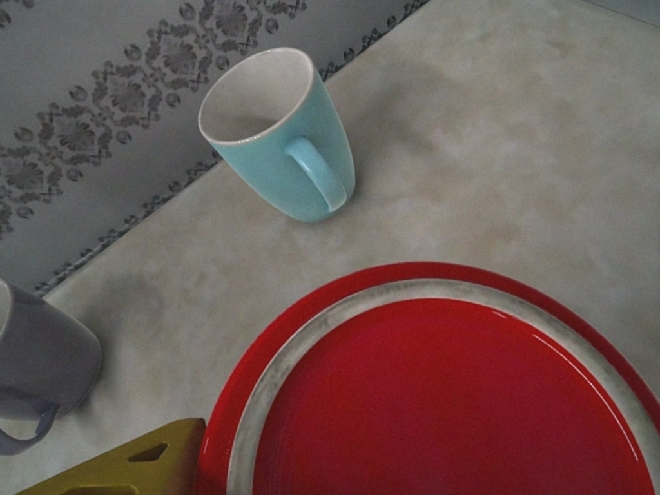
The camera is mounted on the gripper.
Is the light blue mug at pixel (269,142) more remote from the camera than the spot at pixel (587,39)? no
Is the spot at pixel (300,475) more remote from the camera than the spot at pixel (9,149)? no
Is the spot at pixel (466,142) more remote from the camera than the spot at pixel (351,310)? yes
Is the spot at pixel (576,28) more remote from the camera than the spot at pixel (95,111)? no
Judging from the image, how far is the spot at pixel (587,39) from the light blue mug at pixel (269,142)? 10.0 inches
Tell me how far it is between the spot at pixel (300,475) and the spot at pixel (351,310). 1.1 inches
